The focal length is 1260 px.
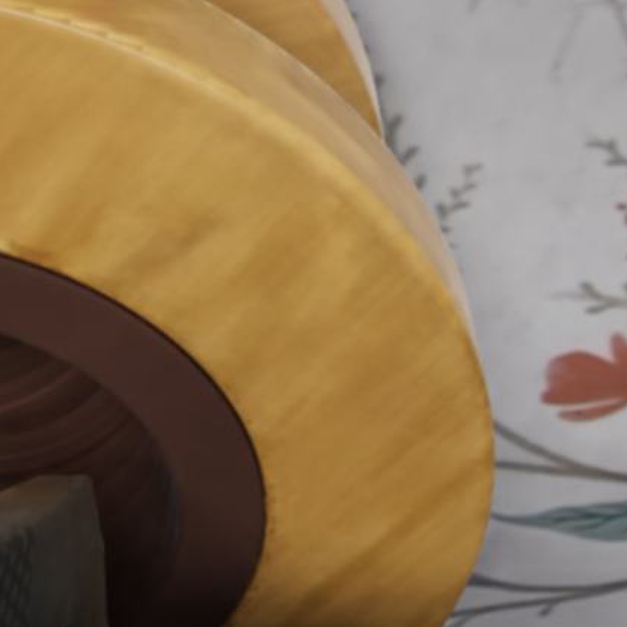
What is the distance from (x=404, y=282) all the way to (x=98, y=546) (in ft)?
0.098

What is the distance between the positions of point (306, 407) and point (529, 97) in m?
0.062

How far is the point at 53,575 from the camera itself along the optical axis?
8.3 cm

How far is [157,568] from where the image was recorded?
0.390 ft

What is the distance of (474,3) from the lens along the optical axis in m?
0.140

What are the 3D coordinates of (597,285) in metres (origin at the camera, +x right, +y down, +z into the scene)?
(0.038, -0.004, 0.168)

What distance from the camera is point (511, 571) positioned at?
20.4 centimetres

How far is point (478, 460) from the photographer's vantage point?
0.109 meters

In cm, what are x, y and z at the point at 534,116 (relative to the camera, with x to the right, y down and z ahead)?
(2.7, -2.4, 15.1)

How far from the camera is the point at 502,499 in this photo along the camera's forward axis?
0.636ft

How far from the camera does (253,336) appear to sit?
0.099 meters

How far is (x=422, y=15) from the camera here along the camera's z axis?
0.141m

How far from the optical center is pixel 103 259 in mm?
93

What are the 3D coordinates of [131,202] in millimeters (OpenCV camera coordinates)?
(-13, -8, 90)
